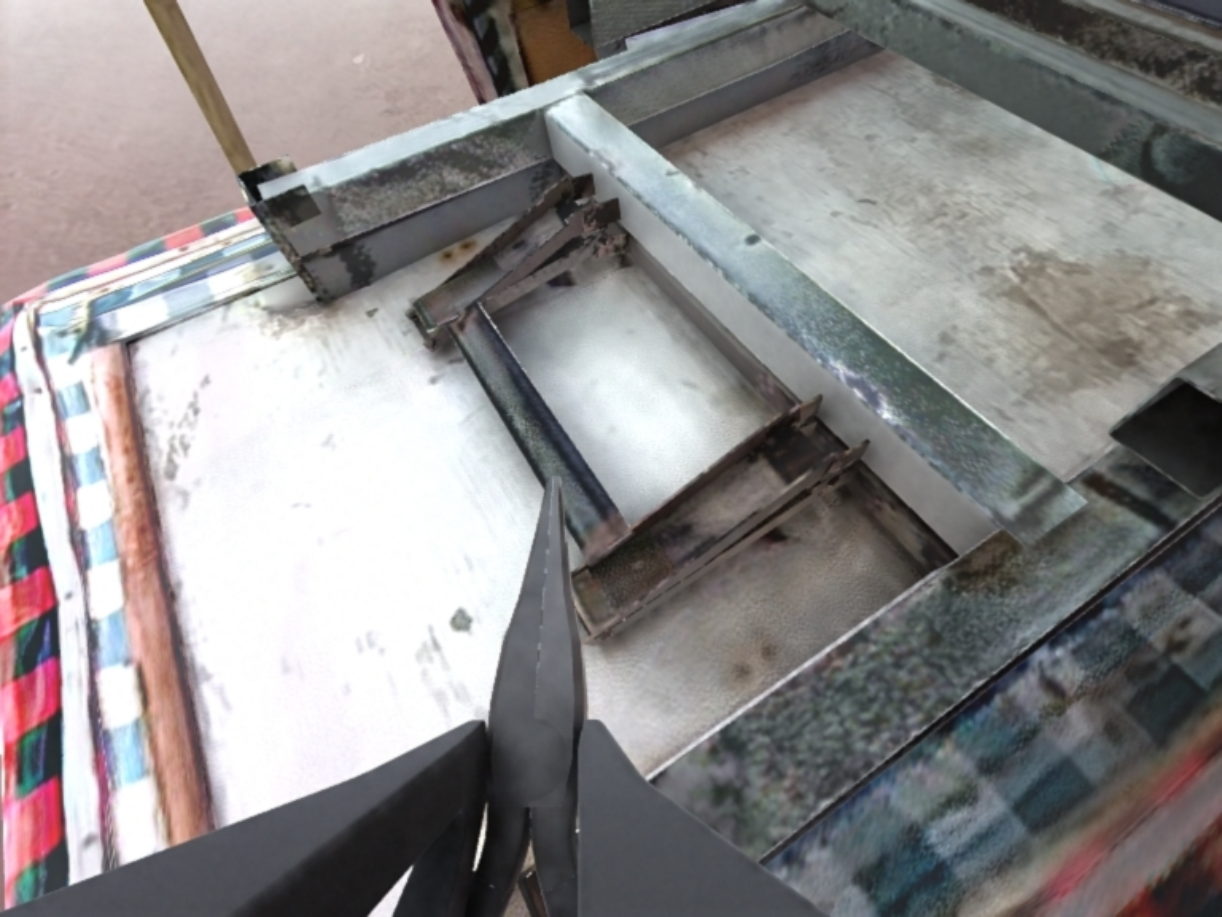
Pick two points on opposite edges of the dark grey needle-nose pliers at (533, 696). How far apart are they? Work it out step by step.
True span ≈ 1.7 cm
Opposite edges: (491, 695), (586, 699)
Span in pixels = √((586 - 491)² + (699 - 695)²) = 95 px
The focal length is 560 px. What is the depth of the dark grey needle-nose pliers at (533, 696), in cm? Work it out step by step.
Depth = focal length × true span / span in pixels = 560 × 1.7 / 95 = 10.0 cm
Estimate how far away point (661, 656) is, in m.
0.225
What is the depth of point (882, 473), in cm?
21.9
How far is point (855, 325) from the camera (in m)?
0.223
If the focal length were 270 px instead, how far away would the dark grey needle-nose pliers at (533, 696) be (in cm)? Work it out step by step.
Depth = focal length × true span / span in pixels = 270 × 1.7 / 95 = 4.8 cm
